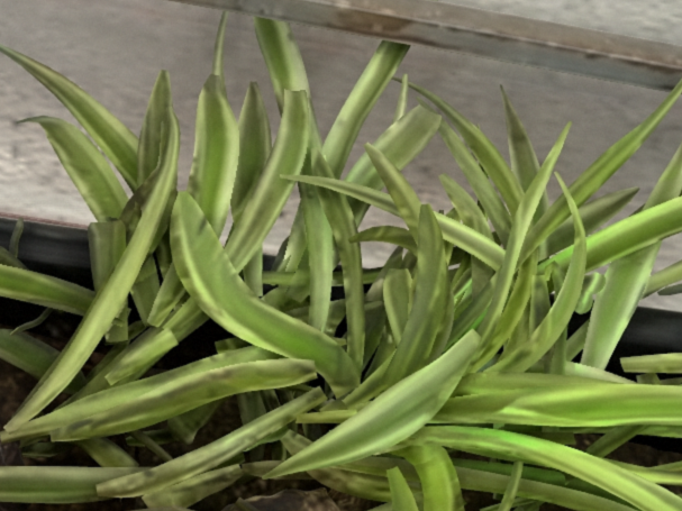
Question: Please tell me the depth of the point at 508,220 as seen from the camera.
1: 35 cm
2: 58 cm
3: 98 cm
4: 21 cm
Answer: 2

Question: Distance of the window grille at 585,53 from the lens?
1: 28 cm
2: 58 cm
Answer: 2

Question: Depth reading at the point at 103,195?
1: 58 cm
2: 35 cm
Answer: 1

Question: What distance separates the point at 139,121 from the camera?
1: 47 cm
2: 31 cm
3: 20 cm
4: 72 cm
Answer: 4

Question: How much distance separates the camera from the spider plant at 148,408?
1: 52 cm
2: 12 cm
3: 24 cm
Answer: 1

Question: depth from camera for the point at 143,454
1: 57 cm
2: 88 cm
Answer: 1

